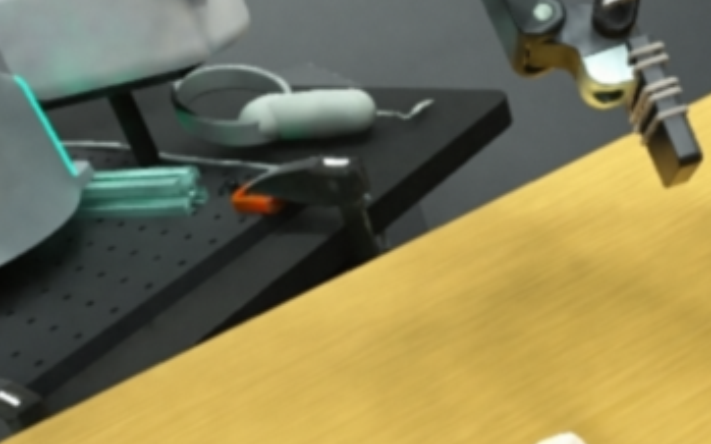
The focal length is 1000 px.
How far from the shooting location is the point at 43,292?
0.642 metres

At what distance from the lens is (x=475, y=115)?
0.720m

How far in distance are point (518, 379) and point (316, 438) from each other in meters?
0.076

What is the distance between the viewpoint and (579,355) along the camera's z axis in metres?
0.354

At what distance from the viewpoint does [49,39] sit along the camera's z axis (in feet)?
2.341

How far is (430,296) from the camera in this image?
42.9 cm

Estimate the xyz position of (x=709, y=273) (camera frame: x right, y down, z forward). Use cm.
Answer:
(13.7, 2.0, 37.3)

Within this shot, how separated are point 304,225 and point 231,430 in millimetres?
267

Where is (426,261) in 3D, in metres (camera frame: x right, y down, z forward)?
(0.034, 0.018, 0.459)

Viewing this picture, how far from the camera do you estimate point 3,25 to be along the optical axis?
2.364ft

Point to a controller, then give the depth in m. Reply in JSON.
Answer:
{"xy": [314, 123], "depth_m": 0.747}

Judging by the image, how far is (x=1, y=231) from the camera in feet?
2.041

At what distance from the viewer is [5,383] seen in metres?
0.482

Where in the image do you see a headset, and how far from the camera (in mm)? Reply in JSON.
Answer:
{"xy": [68, 21], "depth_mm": 702}
